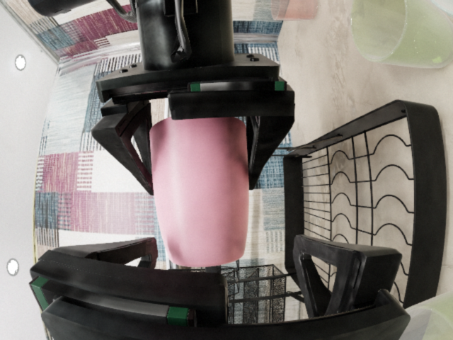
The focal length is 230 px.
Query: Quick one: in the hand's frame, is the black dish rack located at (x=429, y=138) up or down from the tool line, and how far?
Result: 0.077 m up
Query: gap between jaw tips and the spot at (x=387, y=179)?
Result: ~0.249 m
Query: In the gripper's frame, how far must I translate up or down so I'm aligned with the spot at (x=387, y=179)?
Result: 0.016 m up
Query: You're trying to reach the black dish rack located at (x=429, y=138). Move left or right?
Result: right
